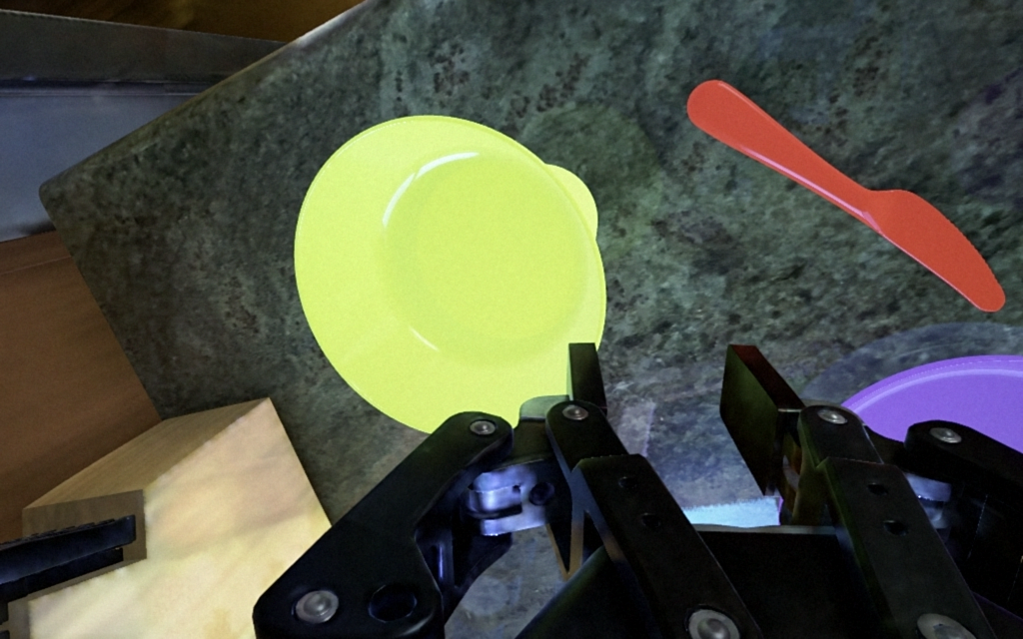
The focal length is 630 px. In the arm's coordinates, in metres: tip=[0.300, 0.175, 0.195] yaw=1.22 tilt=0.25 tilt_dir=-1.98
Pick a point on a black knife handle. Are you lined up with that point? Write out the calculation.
Black knife handle: pixel (34, 562)
Where the gripper would land: (681, 239)
Error right in the image ~ -0.270 m
Error up in the image ~ -0.132 m
Image right, in the arm's axes = (cos(yaw), sin(yaw)) = (cos(1.22), sin(1.22)) = (0.344, 0.939)
Image up, in the arm's axes = (-sin(yaw), cos(yaw)) = (-0.939, 0.344)
Move = error right * image right + error up * image up = -0.270 * (0.344, 0.939) + (-0.132) * (-0.939, 0.344) = (0.031, -0.299) m
Goal = tip + move = (0.300, 0.175) + (0.031, -0.299) = (0.331, -0.124) m
Distance to move = sqrt(0.031**2 + (-0.299)**2) = 0.301 m
Lined up (within 0.02 m)? 0.301 >= 0.02, so no
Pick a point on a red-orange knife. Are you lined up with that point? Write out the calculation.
Red-orange knife: pixel (897, 211)
Where the gripper would land: (681, 239)
Error right in the image ~ 0.095 m
Error up in the image ~ 0.021 m
Image right, in the arm's axes = (cos(yaw), sin(yaw)) = (cos(1.22), sin(1.22)) = (0.344, 0.939)
Image up, in the arm's axes = (-sin(yaw), cos(yaw)) = (-0.939, 0.344)
Move = error right * image right + error up * image up = 0.095 * (0.344, 0.939) + 0.021 * (-0.939, 0.344) = (0.013, 0.096) m
Goal = tip + move = (0.300, 0.175) + (0.013, 0.096) = (0.313, 0.271) m
Distance to move = sqrt(0.013**2 + 0.096**2) = 0.097 m
Lined up (within 0.02 m)? 0.097 >= 0.02, so no
